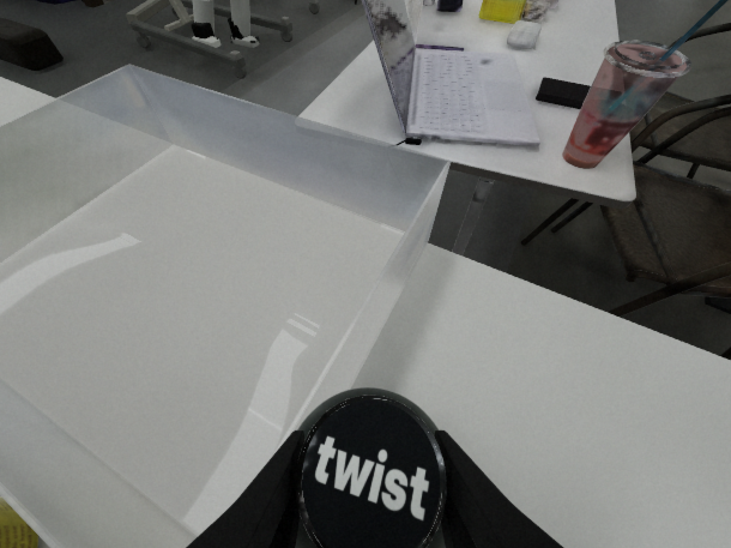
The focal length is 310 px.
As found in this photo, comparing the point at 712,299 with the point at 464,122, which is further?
the point at 712,299

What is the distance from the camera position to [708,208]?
88.2 centimetres

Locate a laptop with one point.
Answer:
[449,89]

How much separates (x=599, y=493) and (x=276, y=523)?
20.9 cm

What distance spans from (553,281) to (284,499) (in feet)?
4.460

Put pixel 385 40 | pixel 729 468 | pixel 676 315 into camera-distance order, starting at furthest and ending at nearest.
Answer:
pixel 676 315 > pixel 385 40 > pixel 729 468

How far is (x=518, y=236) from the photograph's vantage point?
1339 mm

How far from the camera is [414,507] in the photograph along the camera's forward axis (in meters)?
0.072

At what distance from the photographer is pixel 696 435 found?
0.201 m

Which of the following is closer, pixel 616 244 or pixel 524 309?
pixel 524 309

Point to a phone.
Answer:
(561, 97)

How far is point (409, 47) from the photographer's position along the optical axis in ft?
2.236

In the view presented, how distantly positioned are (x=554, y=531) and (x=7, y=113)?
730mm

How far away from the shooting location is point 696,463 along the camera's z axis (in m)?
0.193

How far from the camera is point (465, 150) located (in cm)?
55.0

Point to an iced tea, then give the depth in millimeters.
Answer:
[626, 90], 414 millimeters

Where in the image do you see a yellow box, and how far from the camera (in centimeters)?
(500, 6), 86.6 centimeters

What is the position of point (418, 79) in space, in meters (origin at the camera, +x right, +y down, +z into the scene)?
(0.114, -0.416, 0.670)

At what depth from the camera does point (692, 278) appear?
0.658 meters

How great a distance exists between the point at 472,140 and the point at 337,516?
598mm

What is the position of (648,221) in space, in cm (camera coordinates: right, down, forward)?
(72.5, -13.5, 80.5)
